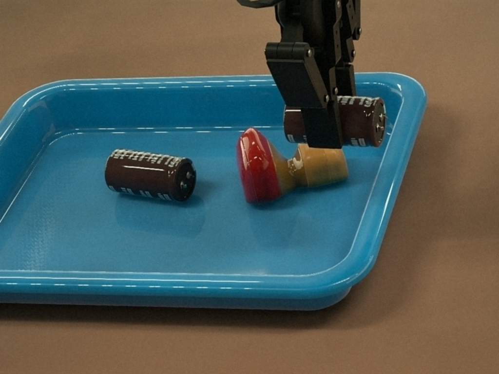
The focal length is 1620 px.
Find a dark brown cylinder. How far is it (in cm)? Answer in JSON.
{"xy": [166, 175], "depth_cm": 116.2}
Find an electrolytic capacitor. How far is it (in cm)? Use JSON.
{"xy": [362, 114], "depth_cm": 102.9}
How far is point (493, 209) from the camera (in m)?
1.106
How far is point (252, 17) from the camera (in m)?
1.406
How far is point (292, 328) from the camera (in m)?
1.040
